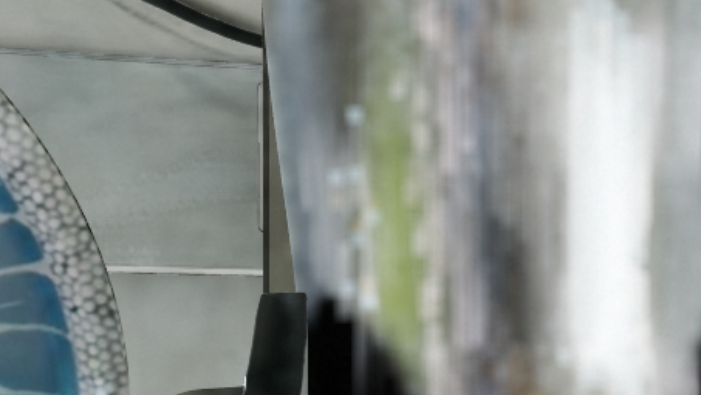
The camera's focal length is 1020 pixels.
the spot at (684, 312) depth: 5.6 inches
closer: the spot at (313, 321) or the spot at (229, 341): The spot at (313, 321)
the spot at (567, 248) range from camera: 5.4 inches
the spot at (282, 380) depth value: 5.1 inches
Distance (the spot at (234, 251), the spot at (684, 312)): 15.0 inches
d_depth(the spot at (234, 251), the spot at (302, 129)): 13.8 inches
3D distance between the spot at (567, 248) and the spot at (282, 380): 1.7 inches
